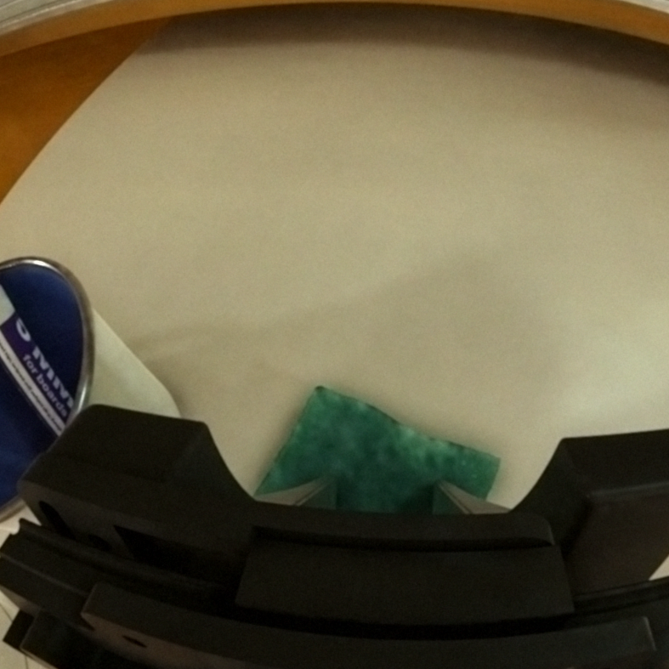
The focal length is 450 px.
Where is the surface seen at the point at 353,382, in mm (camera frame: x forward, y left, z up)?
(199, -8, -22)

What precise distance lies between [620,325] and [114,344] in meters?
0.226

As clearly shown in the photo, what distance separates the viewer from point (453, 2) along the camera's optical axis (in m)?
0.238

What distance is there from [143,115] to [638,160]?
399mm

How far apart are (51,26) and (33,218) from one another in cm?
20.8

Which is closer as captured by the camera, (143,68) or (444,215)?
(444,215)

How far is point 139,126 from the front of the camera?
318mm

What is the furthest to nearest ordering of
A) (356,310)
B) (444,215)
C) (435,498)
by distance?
(444,215) → (356,310) → (435,498)

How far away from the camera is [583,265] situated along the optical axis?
214mm

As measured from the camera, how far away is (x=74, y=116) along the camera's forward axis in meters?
0.347

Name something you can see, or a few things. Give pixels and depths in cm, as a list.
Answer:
- marker [43,399]: 14.9 cm

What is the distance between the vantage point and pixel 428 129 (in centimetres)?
27.8

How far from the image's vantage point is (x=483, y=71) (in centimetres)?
31.2

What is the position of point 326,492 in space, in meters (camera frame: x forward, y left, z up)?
(0.134, 0.003, -0.049)

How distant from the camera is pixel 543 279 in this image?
21.3 centimetres

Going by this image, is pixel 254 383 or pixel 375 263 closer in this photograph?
pixel 254 383

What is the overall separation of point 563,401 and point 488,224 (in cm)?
10.7

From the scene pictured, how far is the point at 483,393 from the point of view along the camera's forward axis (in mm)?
190
